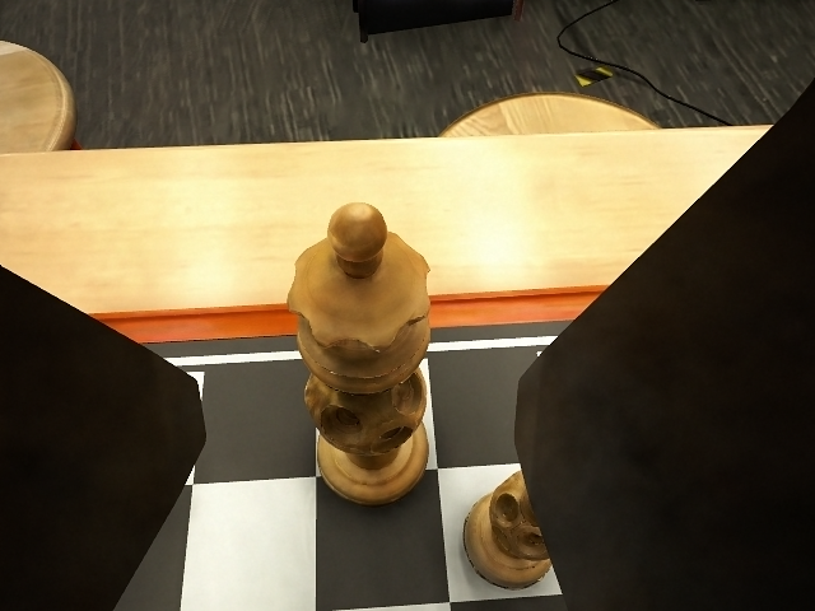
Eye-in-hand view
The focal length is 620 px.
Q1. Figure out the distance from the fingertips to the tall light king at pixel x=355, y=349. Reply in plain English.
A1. 0.020 m, roughly.

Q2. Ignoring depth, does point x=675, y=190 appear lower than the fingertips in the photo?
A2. No.

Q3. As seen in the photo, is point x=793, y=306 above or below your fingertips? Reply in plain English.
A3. In the photo, point x=793, y=306 is above the fingertips.

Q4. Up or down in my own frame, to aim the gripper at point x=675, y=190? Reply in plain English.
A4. The gripper should go down.

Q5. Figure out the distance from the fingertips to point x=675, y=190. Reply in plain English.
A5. I estimate 0.240 m.

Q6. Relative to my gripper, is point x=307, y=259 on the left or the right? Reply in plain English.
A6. Hmm, left.

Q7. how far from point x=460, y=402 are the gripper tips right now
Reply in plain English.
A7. Looks like 0.119 m.

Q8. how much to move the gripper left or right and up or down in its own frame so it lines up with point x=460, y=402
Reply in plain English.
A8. Go 0.026 m right and 0.062 m down.

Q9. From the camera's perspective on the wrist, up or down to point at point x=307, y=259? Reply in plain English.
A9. Needs to go up.

